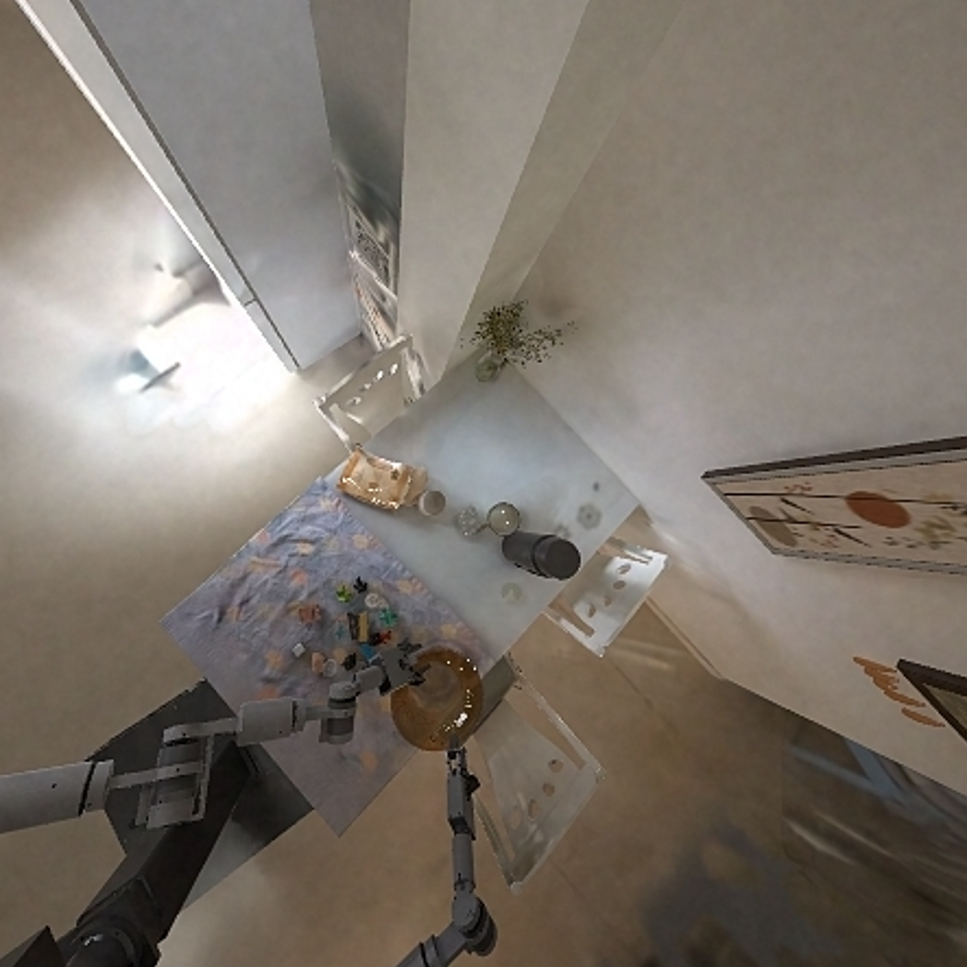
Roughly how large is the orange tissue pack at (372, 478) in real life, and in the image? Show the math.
Real size ≈ 20.8 cm
Edges: (344, 469), (408, 490)
Size in pixels = √((408 − 344)² + (490 − 469)²) = 67 px
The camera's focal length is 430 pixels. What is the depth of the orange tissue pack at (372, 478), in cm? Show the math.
Depth = focal length × real size ÷ size in pixels = 430 × 20.8 ÷ 67 = 133.5 cm
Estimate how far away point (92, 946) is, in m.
0.815
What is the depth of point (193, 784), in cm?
75.7
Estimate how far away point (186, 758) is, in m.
0.765
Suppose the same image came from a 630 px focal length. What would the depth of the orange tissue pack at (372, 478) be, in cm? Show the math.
Depth = focal length × real size ÷ size in pixels = 630 × 20.8 ÷ 67 = 195.6 cm
